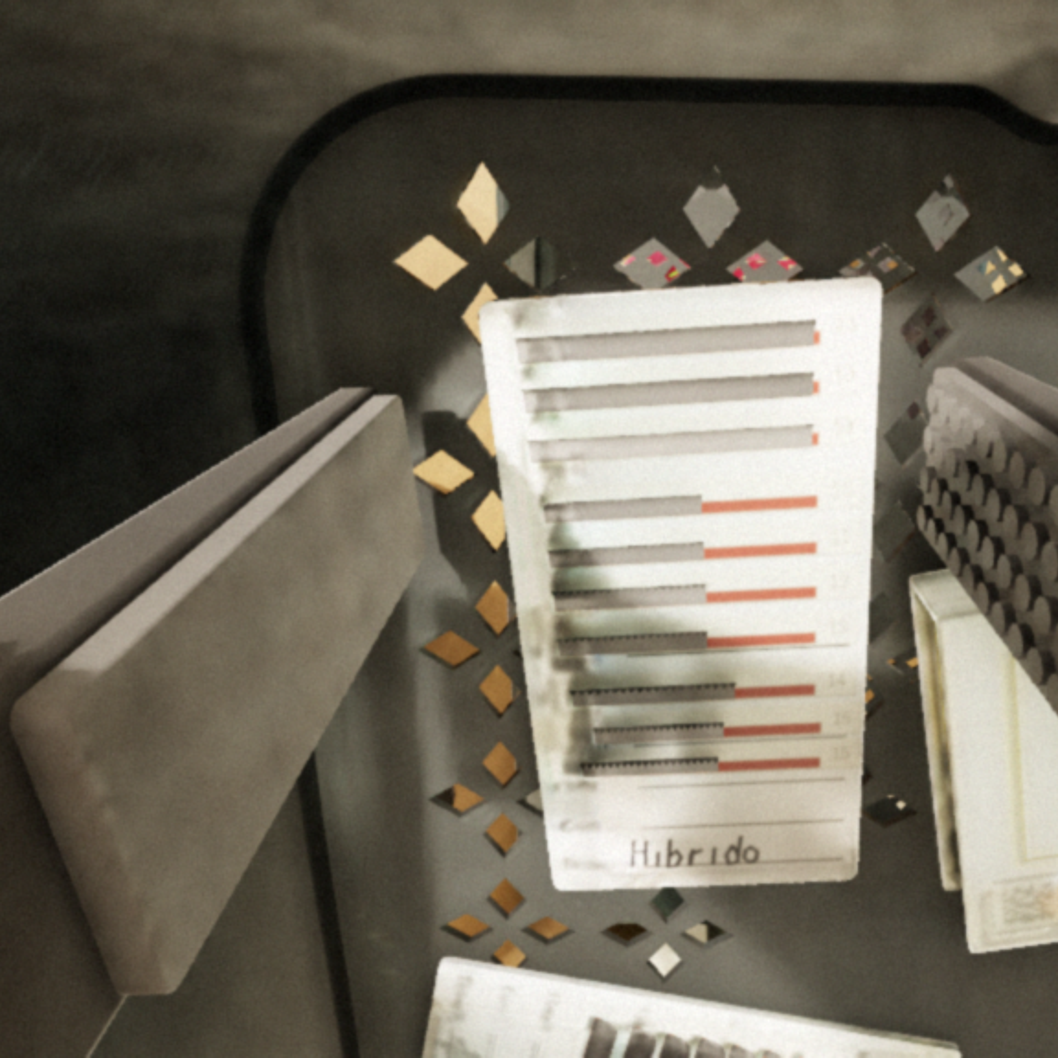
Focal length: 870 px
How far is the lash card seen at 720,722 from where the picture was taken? 131 millimeters
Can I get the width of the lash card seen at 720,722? 51 millimeters
